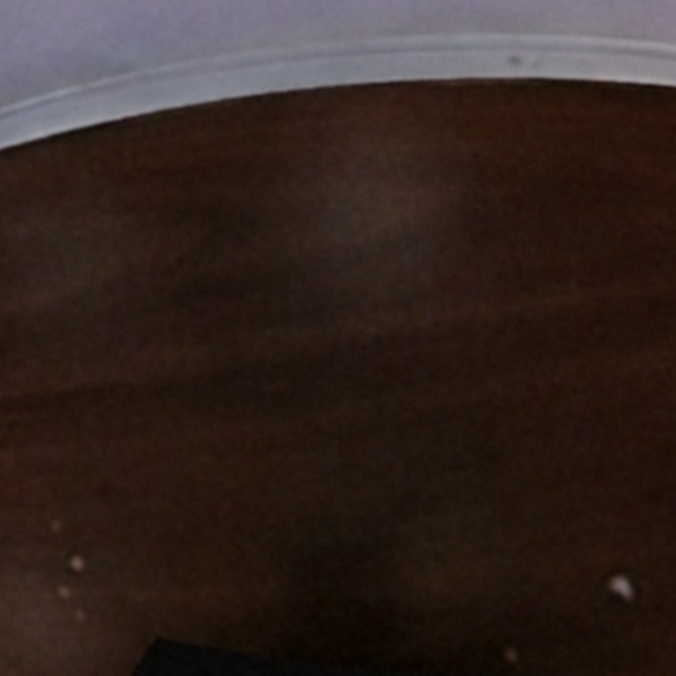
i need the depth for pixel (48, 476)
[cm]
~14.8 centimeters.
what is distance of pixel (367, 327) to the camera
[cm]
~15.7 centimeters.
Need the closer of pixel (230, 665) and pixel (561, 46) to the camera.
Pixel (230, 665).
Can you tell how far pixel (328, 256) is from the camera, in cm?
~16.5 centimeters.
